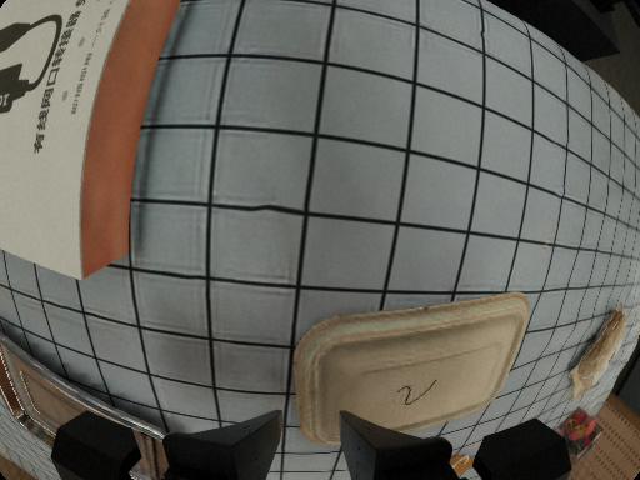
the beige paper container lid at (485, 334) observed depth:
15.3 cm
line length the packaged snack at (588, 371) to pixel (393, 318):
30.3 cm
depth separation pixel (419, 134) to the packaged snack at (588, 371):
5.6 cm
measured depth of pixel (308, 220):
13.2 cm
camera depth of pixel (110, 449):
5.0 cm
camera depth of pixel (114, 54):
6.8 cm
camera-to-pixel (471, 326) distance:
15.4 cm
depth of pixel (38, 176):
7.0 cm
